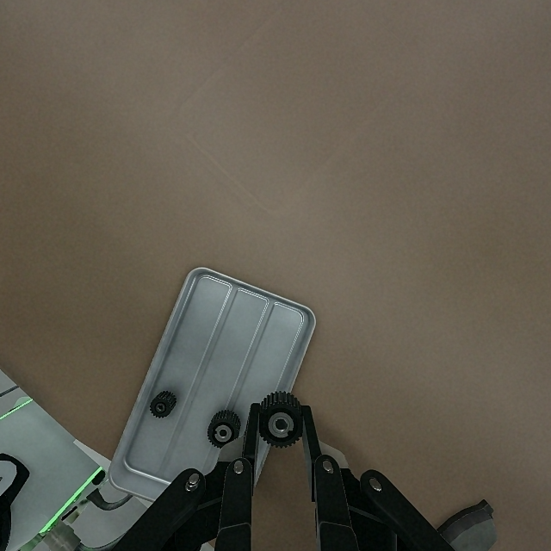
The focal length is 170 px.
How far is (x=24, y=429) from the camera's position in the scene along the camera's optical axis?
0.218m

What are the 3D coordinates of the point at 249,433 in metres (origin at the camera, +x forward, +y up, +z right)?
(0.098, -0.092, -0.015)

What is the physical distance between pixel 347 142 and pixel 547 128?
9.25 inches

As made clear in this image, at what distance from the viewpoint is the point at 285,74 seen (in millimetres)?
190

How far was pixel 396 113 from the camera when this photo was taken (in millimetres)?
192

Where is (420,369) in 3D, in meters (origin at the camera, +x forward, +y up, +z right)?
(0.192, -0.107, 0.165)

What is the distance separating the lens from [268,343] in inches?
7.28

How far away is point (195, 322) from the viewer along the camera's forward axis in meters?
0.183

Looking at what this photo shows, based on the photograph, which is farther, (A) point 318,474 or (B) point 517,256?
(B) point 517,256

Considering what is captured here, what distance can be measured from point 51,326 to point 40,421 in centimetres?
16.7

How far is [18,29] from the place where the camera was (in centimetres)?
18.4

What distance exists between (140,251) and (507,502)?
504 mm

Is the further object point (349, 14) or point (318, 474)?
point (349, 14)

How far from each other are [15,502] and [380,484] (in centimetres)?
37.0

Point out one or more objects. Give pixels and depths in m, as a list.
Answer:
- small black gear [168,404]: 0.173 m

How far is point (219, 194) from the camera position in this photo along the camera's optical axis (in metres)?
0.188

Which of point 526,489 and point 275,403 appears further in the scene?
point 526,489

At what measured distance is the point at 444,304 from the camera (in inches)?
7.60
